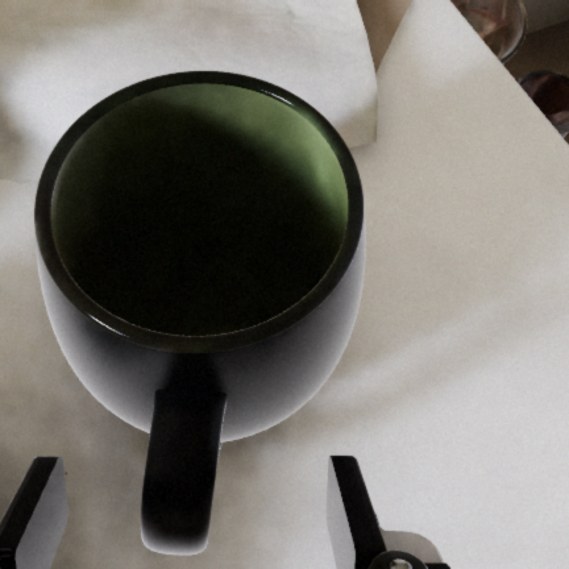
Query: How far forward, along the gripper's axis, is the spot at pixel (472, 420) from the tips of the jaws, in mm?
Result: 71mm.
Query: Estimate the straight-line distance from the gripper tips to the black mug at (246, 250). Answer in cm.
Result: Distance is 11.0cm.
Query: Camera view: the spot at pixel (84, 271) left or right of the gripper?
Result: I'd say left.
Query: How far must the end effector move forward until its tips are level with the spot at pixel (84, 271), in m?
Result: I'd say 0.072m.
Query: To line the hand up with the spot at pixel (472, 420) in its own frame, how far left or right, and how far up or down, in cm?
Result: It's 10.6cm right and 2.8cm down.
